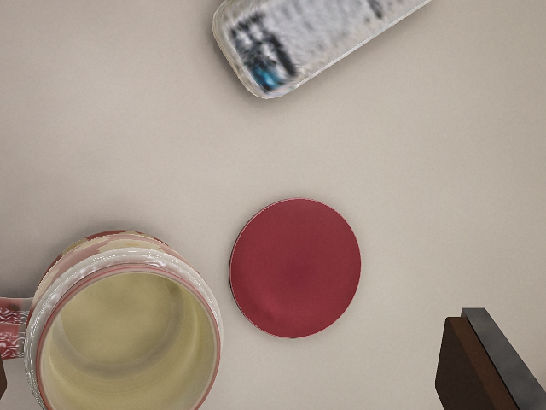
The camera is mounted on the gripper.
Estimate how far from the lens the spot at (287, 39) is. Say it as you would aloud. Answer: Thirty-three centimetres
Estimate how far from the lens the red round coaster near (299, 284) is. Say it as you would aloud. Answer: Thirty-seven centimetres
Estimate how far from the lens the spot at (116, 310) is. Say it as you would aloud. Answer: Thirty-three centimetres
